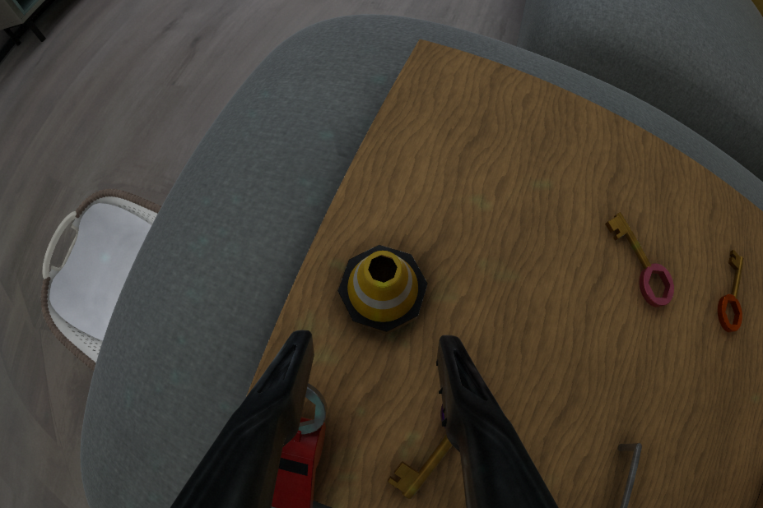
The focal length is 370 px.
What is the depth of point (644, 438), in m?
0.137
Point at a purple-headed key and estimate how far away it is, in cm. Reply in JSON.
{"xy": [411, 476], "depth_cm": 13.2}
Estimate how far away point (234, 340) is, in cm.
17.6
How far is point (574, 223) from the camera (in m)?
0.163
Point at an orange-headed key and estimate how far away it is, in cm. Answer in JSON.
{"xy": [737, 261], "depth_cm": 15.5}
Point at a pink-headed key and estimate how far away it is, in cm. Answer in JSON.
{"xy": [654, 268], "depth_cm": 15.3}
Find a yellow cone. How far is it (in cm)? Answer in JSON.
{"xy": [374, 311], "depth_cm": 13.6}
